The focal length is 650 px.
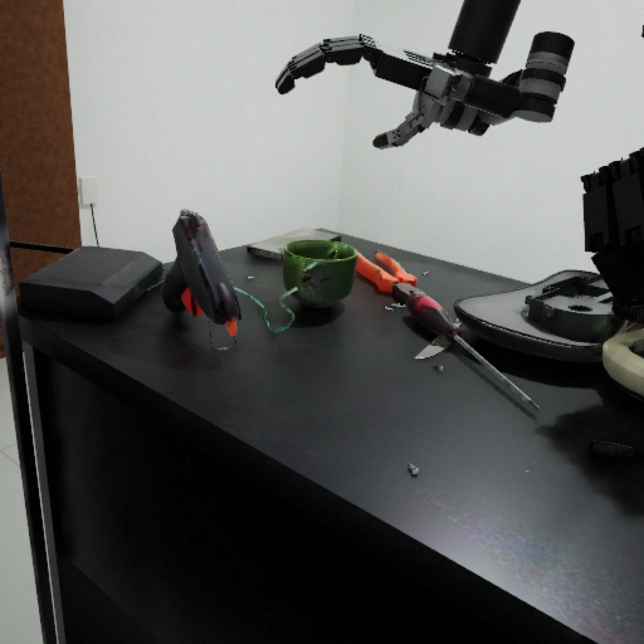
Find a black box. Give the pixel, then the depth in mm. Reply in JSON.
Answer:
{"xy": [110, 292], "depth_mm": 752}

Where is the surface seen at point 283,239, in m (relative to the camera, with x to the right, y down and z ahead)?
(-0.064, -0.138, 1.079)

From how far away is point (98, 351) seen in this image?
666 mm

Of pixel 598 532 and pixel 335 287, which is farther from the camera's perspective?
pixel 335 287

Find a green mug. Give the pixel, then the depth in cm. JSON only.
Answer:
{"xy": [307, 266], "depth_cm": 77.7}

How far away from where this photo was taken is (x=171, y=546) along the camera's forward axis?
712mm

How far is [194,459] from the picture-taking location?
64.0 cm

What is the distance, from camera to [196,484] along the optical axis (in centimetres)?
64.8

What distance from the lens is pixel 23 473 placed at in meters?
0.797

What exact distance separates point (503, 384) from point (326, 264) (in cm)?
25.1

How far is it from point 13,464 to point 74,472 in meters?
1.165

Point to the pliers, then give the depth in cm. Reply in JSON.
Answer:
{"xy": [394, 284], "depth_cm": 88.2}

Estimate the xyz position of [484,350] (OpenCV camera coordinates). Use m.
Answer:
(0.185, 0.032, 0.734)

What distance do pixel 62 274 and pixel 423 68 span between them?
24.63 inches

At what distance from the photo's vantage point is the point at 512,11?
126.2 centimetres

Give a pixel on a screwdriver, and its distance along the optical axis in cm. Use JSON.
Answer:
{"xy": [425, 317], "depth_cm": 76.2}

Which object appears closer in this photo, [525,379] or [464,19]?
[525,379]

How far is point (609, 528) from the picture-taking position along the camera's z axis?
1.495 feet

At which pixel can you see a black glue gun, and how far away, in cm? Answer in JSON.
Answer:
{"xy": [201, 258], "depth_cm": 67.4}

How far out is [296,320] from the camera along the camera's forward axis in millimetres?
781

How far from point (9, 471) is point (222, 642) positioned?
1.342m

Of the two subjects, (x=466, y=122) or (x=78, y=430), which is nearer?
(x=78, y=430)
